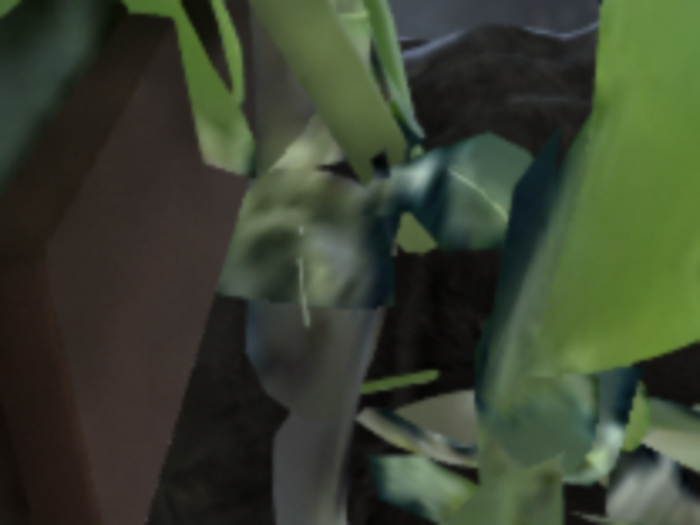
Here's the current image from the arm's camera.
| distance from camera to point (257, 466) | 12.6 cm |
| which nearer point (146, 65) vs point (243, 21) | point (146, 65) |
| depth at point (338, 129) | 10.0 cm |
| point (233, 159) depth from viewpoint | 7.7 cm |
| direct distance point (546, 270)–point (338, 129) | 4.0 cm |
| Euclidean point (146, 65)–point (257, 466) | 7.0 cm |
